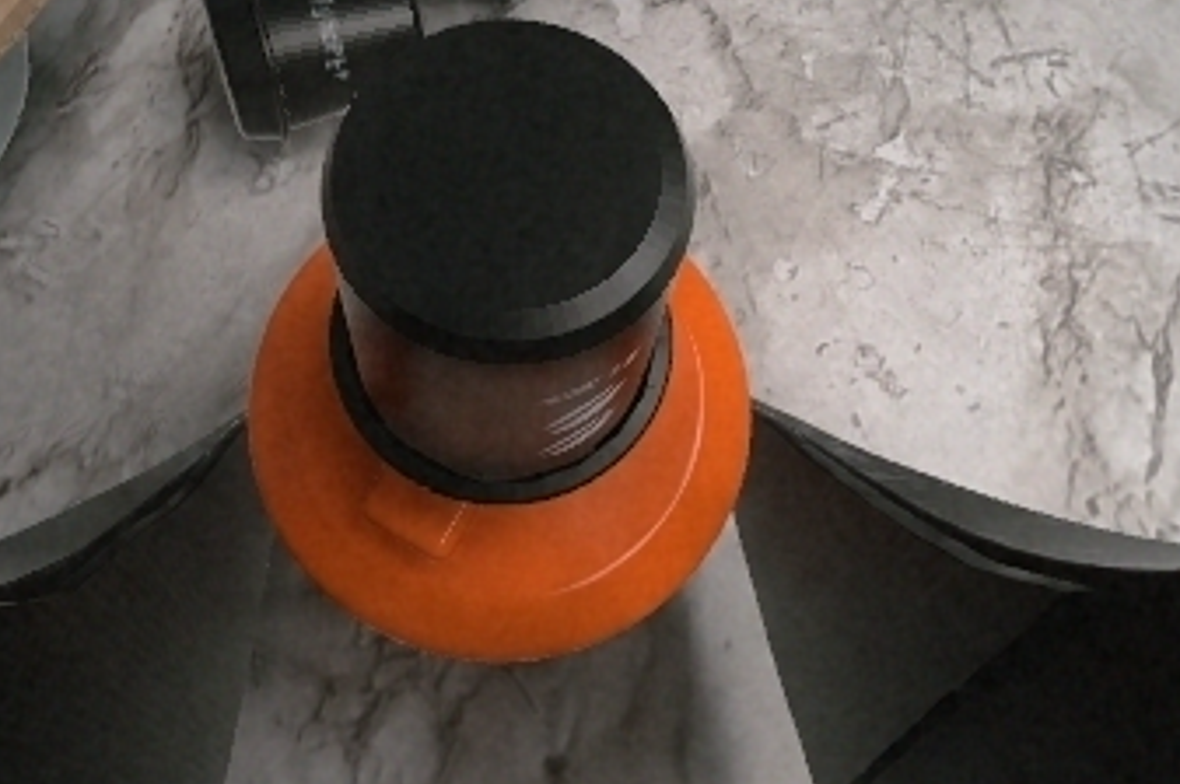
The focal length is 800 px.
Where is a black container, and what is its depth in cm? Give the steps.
Position in the image: (537, 250)
Endpoints: (339, 287), (696, 200)
Apparent span = sqrt((696 - 339)^2 + (287 - 200)^2) = 367 px
Actual span ≈ 2.4 cm
Distance = focal length * actual span / apparent span = 800 * 2.4 / 367 = 5.2 cm
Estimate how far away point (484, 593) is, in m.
0.093
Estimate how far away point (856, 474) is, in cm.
10.2
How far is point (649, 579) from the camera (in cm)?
9.5
